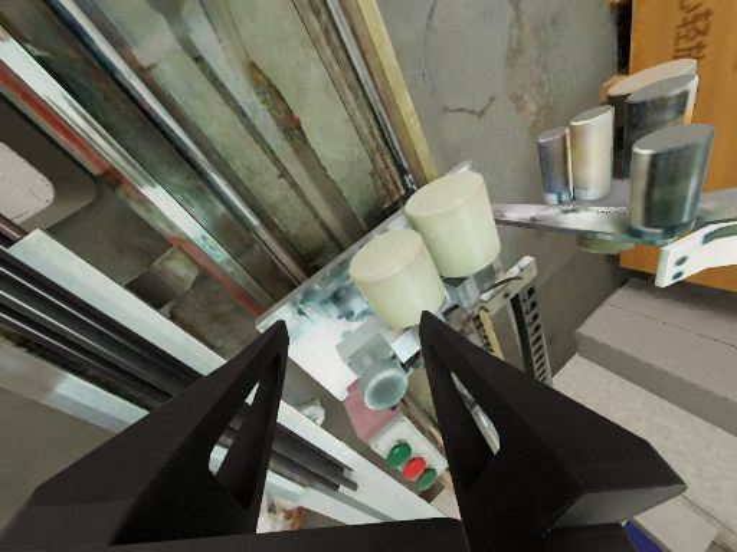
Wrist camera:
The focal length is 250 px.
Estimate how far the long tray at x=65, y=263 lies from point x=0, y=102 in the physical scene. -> 87.9 cm
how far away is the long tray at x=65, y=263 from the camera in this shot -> 18.1 cm
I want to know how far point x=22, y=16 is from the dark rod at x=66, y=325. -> 28.8 cm
